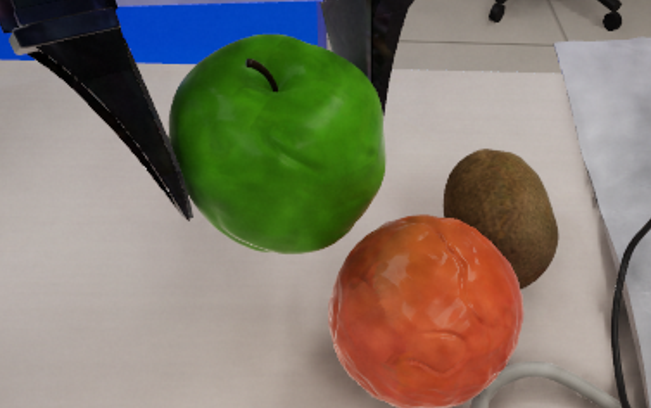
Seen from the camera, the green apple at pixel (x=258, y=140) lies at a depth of 220mm.
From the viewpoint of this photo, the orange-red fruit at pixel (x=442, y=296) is 221mm away.
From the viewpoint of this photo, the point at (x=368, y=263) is 236mm away.
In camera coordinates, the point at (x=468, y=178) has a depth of 297mm.
